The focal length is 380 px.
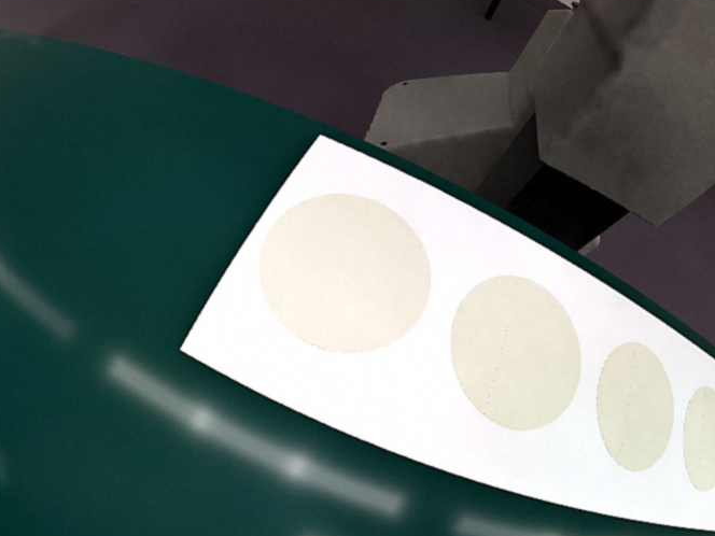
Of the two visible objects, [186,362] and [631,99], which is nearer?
[186,362]

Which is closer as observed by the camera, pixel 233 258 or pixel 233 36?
pixel 233 258

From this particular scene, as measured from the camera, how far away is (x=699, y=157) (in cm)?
22.3

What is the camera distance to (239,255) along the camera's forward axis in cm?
7.9

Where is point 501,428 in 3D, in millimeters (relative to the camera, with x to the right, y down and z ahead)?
(31, 35, 73)

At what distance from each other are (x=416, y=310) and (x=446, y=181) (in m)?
0.042

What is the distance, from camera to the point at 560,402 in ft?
0.256

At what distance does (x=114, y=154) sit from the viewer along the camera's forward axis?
8.7cm

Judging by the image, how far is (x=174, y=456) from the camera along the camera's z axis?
0.062 meters

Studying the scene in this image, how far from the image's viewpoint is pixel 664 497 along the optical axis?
71 mm

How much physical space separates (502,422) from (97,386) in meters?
0.086

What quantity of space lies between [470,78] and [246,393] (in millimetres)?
692

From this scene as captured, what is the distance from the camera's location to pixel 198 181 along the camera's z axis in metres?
0.088

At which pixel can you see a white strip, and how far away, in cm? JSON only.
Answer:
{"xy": [702, 436], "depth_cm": 8.1}

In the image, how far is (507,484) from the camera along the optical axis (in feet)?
0.224

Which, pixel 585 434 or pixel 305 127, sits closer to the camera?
pixel 585 434

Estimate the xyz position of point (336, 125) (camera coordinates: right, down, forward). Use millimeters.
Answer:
(-65, -429, 1094)

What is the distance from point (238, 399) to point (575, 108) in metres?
0.310
